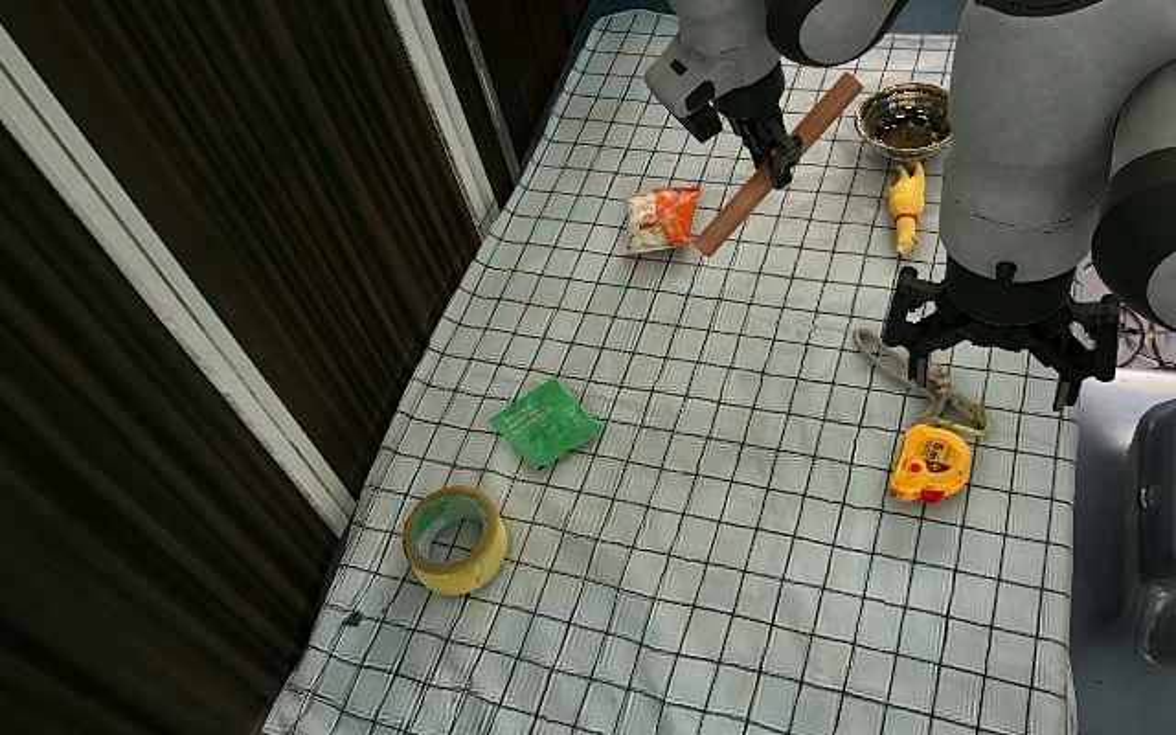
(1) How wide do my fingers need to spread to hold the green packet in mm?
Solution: about 86 mm
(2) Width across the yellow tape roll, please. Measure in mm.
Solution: about 100 mm
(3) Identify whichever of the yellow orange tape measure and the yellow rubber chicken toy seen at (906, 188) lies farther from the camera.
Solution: the yellow rubber chicken toy
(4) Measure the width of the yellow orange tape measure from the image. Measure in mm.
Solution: about 66 mm
